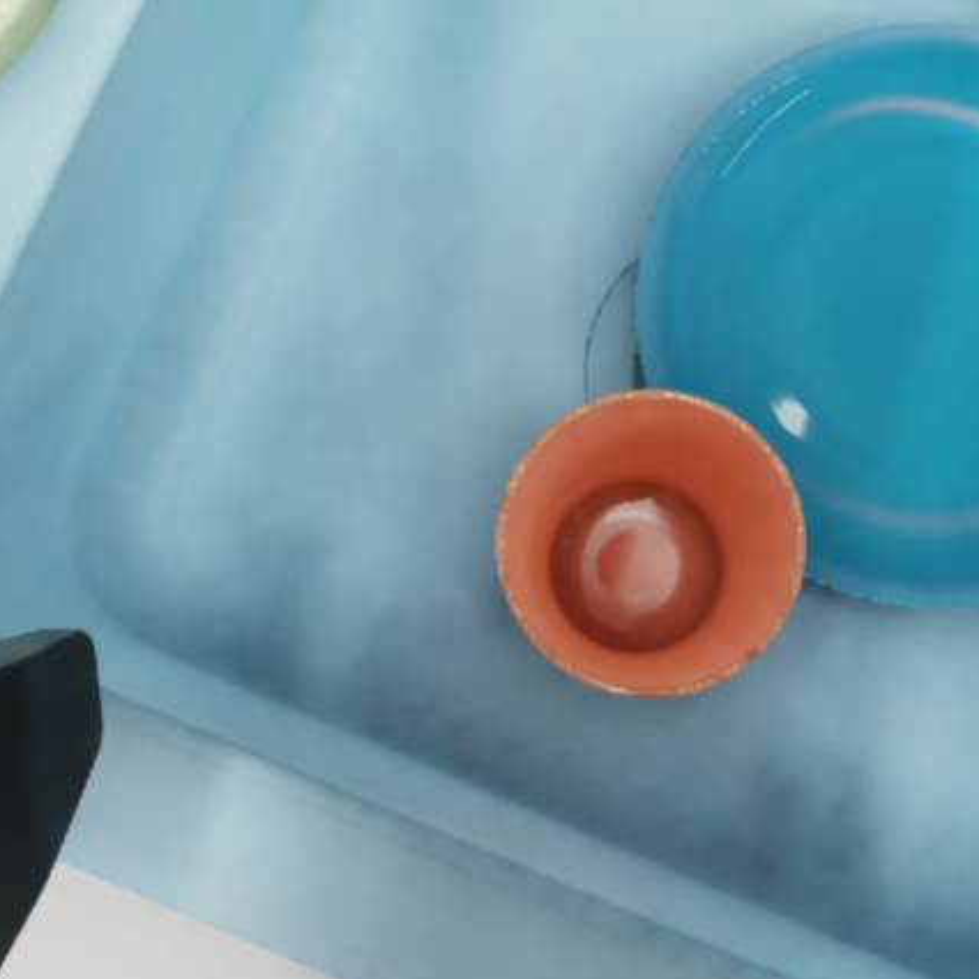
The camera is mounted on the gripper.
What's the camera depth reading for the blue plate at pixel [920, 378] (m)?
0.232 m
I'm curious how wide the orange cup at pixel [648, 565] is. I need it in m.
0.041 m
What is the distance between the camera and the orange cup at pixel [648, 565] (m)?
0.230 m
